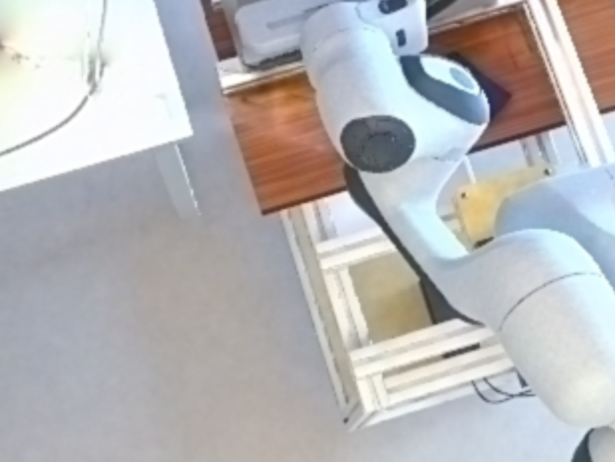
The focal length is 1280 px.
Q1. As seen in the photo, which lies farther from the camera: the spot at pixel (576, 216) or the spot at pixel (297, 138)?
A1. the spot at pixel (297, 138)

Q2. In this picture, how far from the camera is the spot at pixel (448, 90)?
A2. 1.25 meters

Q3. how much deeper in the frame is the spot at pixel (331, 184) than the spot at pixel (516, 289)
A3. 0.70 meters

Q4. Between the spot at pixel (277, 140) and the spot at pixel (498, 233), what's closest to the camera?
A4. the spot at pixel (498, 233)

Q5. Using depth, how far is the spot at pixel (516, 289) from the spot at pixel (331, 184)?
A5. 0.72 meters

